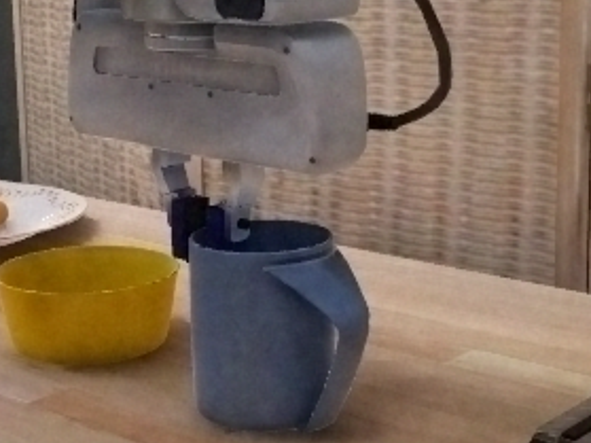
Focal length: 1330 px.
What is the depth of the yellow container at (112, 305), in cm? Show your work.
Actual size ≈ 10.8 cm
Edges: (0, 305), (173, 305)
Apparent size = 173 − 0 = 173 px
Distance = focal length × actual size ÷ apparent size = 1330 × 10.8 ÷ 173 = 83.0 cm
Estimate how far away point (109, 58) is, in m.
0.755
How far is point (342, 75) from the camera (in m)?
0.665
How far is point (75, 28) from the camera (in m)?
0.767
